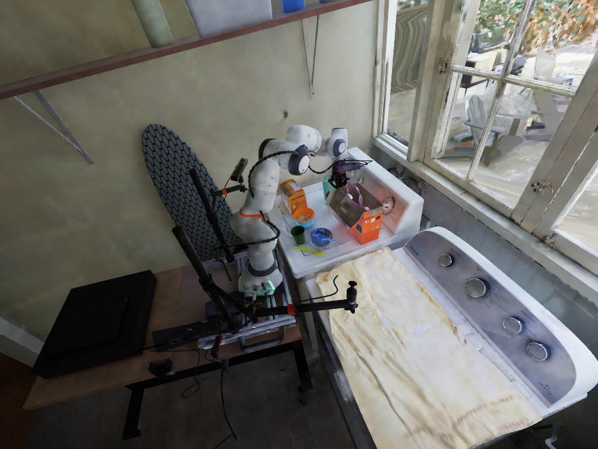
Please tell me whether the spot at (x=354, y=172) or the black rectangular slab at (x=82, y=328) is farther from the camera.
=> the spot at (x=354, y=172)
Estimate depth: the spot at (x=190, y=147). Answer in meters.
=> about 1.51 m
I'm trying to tell which is farther from the camera, the cream yellow cloth at (x=426, y=402) or the orange detergent box at (x=368, y=231).
=> the orange detergent box
How far does the bottle at (x=150, y=26) lie from the point of view of this shot, in meters?
=> about 1.04 m
Would the black flat box at (x=89, y=356) be farther from the viewpoint than the spot at (x=45, y=254)?
=> no
I want to know how far the spot at (x=74, y=306) is from the camera. Answer in meters.
=> about 1.29 m
How far does the camera sit from the spot at (x=354, y=32), in meters?
=> about 1.46 m
